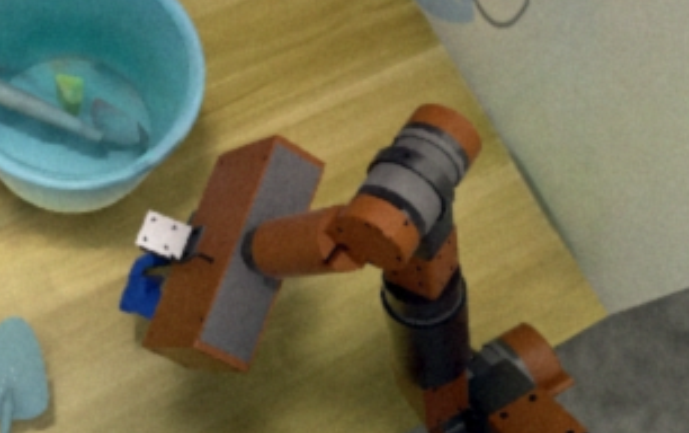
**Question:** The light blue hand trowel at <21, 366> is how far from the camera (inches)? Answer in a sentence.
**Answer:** The light blue hand trowel at <21, 366> appears at a camera distance of 34.6 inches.

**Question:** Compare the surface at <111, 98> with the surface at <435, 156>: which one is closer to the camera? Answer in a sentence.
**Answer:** Of the two, the surface at <111, 98> and the surface at <435, 156>, the one nearest the camera is the surface at <435, 156>.

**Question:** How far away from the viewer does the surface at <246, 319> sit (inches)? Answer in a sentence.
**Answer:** From the lens, the surface at <246, 319> is about 26.3 inches away.

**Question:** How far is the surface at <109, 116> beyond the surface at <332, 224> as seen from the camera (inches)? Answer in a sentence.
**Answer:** Seen from the camera, the surface at <109, 116> lies further off than the surface at <332, 224> by about 14.2 inches.

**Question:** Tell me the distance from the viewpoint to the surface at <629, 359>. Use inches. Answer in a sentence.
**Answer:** Relative to the camera, the surface at <629, 359> sits at a depth of 75.5 inches.

